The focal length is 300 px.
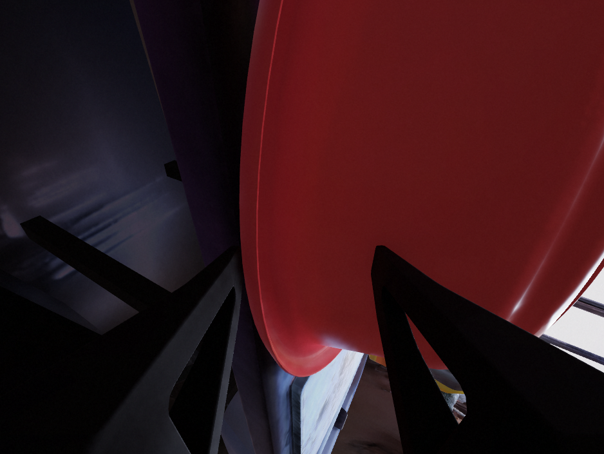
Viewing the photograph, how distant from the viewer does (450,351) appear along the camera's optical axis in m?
0.06

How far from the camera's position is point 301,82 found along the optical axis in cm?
9.8

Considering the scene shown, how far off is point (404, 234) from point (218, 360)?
72mm

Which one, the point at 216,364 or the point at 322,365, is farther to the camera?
the point at 322,365

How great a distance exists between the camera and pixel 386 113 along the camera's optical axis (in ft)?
0.31

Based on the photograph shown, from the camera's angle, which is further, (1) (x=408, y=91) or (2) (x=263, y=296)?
(2) (x=263, y=296)

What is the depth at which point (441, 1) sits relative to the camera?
0.09 m

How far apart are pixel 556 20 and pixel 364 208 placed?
0.229 feet

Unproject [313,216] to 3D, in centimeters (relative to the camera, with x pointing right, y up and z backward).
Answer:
(0.4, 0.4, -11.2)

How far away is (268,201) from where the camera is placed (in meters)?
0.11

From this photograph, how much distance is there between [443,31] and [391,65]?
0.053ft

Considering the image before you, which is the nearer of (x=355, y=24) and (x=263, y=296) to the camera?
(x=355, y=24)

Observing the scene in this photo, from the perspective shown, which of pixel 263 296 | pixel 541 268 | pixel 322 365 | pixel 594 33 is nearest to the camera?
pixel 594 33

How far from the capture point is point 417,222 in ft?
0.34

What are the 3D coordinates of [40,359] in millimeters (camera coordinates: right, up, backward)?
(-481, -244, -547)

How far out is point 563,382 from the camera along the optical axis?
44mm

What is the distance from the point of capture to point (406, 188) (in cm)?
9.9

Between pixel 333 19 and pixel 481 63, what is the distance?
0.147 feet

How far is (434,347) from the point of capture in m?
0.07

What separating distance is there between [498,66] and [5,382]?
76.8 cm

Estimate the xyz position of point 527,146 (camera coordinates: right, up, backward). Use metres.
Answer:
(0.063, 0.022, -0.087)

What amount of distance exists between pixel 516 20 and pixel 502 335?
0.08 m

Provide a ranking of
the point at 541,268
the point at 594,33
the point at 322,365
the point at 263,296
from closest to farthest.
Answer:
the point at 594,33 → the point at 541,268 → the point at 263,296 → the point at 322,365
